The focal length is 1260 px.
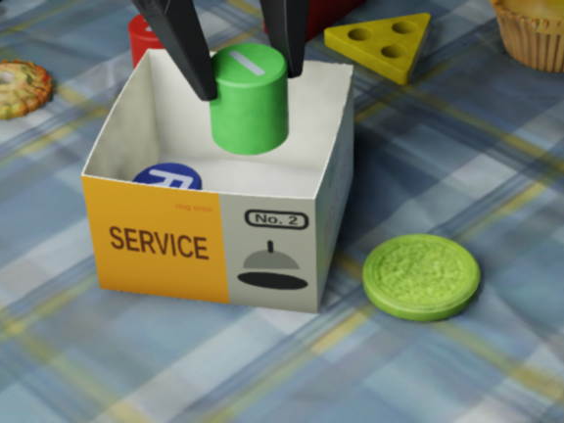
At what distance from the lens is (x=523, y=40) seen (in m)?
0.586

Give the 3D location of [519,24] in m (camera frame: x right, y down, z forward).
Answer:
(0.109, -0.085, 0.577)

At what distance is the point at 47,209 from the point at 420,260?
159 millimetres

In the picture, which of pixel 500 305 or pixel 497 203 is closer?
pixel 500 305

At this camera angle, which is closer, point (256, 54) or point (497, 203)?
point (256, 54)

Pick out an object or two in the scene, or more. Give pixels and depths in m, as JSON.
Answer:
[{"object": "yellow triangle", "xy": [403, 48], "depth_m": 0.601}, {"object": "green cylinder", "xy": [262, 69], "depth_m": 0.431}, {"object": "light green round cookie", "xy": [406, 263], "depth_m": 0.485}]

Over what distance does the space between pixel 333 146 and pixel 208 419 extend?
4.29 inches

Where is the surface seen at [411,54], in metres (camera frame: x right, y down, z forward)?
(0.061, -0.074, 0.596)

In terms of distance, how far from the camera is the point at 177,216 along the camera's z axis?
45.4cm

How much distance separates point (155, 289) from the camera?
482 mm

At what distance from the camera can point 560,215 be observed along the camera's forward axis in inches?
20.22

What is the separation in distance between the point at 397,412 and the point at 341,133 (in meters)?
0.110

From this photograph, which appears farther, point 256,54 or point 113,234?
point 113,234

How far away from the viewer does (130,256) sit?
47.3 cm

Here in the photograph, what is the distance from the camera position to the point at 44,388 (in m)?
0.449

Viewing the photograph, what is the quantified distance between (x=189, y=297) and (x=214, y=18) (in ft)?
0.689

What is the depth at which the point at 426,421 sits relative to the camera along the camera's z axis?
43.1 cm

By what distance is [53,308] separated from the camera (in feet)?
1.577
